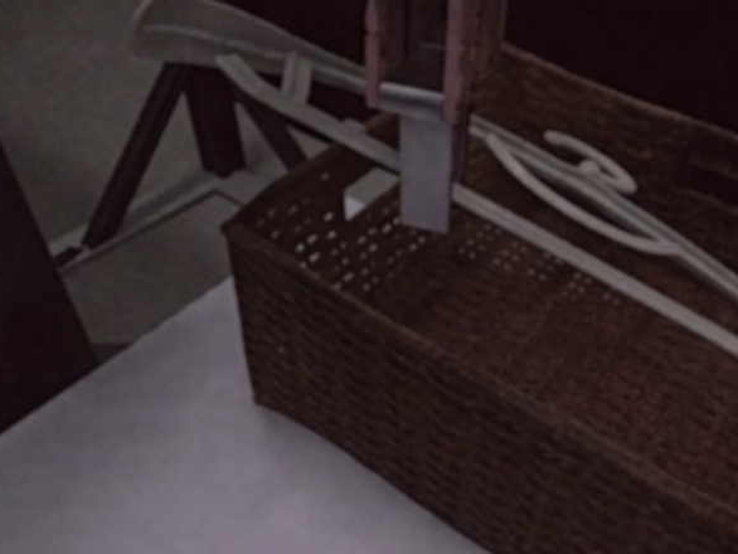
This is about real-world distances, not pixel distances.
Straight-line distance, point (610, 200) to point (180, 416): 27.0 cm.
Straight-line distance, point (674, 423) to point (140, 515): 29.3 cm.
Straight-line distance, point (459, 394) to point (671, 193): 26.0 cm.
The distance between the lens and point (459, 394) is 30.8 cm.
